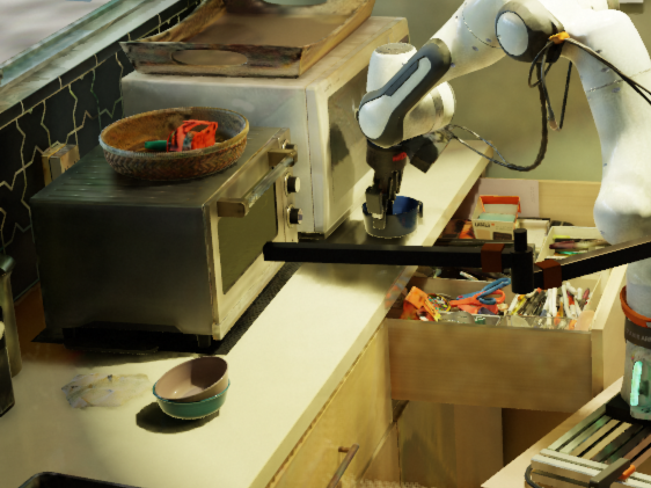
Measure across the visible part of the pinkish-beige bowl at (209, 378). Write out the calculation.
Real size ≈ 11.7 cm
Edge pixels: (154, 390), (228, 371)
Apparent size = sqrt((228 - 154)^2 + (390 - 371)^2) = 76 px
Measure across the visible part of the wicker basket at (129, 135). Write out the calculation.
Real size ≈ 23.3 cm
Edge pixels: (104, 149), (246, 138)
Apparent size = sqrt((246 - 104)^2 + (149 - 138)^2) = 142 px
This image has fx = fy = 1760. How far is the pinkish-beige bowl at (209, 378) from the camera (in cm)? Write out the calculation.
Depth = focal length * real size / apparent size = 1760 * 11.7 / 76 = 270.9 cm
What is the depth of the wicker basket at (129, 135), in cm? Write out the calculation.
Depth = focal length * real size / apparent size = 1760 * 23.3 / 142 = 288.8 cm
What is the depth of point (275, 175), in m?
2.918
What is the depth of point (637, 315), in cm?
273.6
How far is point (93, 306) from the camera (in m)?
2.872
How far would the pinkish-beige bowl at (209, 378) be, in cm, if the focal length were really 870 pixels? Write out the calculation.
Depth = focal length * real size / apparent size = 870 * 11.7 / 76 = 133.9 cm
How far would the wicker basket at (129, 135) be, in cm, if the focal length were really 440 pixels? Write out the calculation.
Depth = focal length * real size / apparent size = 440 * 23.3 / 142 = 72.2 cm
